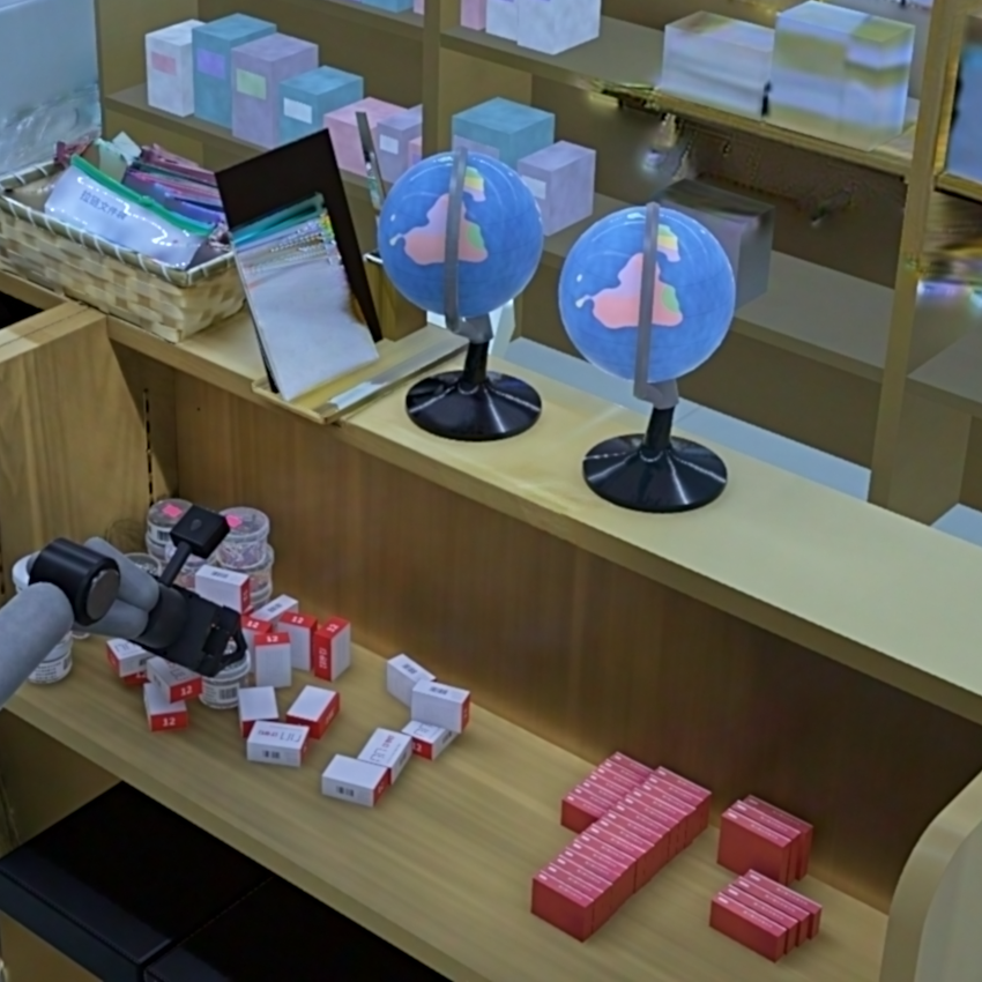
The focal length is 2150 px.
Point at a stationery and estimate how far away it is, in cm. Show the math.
Location: (305, 260)
Endpoints: (269, 211), (330, 382)
Size in the image = √((330 - 269)² + (382 - 211)²) = 182 px
Actual size ≈ 16.7 cm
Distance from the camera = focal length × actual size / size in the image = 2150 × 16.7 / 182 = 197.3 cm
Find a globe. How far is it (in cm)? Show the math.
Location: (476, 223)
Endpoints: (460, 145), (460, 441)
Size in the image = 441 - 145 = 296 px
Actual size ≈ 26.3 cm
Distance from the camera = focal length × actual size / size in the image = 2150 × 26.3 / 296 = 191.0 cm
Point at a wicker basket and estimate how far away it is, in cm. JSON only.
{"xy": [25, 245], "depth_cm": 217.5}
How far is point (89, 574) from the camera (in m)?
1.834
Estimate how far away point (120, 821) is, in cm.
231.4
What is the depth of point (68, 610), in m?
1.830
